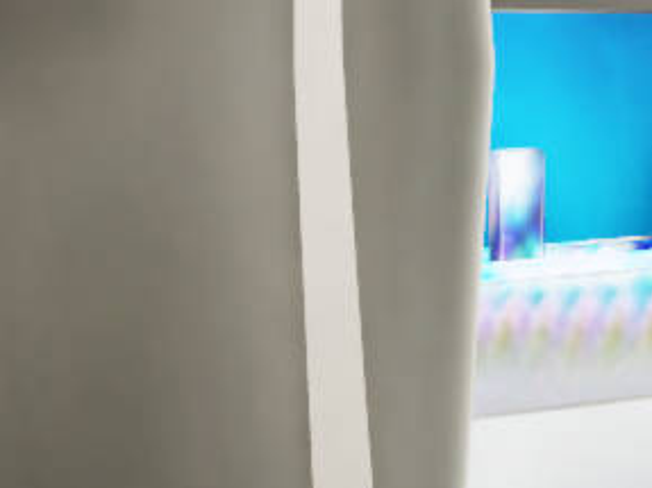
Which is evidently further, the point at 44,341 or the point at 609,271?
the point at 609,271

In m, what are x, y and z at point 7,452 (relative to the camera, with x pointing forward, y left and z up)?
(0.086, 0.022, -0.014)

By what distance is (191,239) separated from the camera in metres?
0.082

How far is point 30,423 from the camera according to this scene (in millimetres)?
85

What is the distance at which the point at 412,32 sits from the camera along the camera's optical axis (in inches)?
3.16

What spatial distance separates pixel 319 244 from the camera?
0.081 meters

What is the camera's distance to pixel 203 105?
0.263 ft

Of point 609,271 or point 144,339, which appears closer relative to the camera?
point 144,339

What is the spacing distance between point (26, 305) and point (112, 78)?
0.016 meters

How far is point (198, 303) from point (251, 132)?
0.46 inches

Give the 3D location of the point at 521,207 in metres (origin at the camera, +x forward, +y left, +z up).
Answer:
(0.269, -0.041, 0.008)

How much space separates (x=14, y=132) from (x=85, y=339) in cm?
1.4

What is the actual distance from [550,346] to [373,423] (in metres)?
0.190

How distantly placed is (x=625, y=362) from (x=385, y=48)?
20.8cm

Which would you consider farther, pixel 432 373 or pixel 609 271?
pixel 609 271

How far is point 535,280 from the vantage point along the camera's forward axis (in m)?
0.268

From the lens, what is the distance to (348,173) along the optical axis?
0.080m

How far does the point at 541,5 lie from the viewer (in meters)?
0.396

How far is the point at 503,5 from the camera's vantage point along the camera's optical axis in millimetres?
392

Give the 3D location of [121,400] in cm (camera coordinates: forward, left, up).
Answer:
(8.4, 1.4, -1.1)

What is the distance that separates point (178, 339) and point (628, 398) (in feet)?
0.682
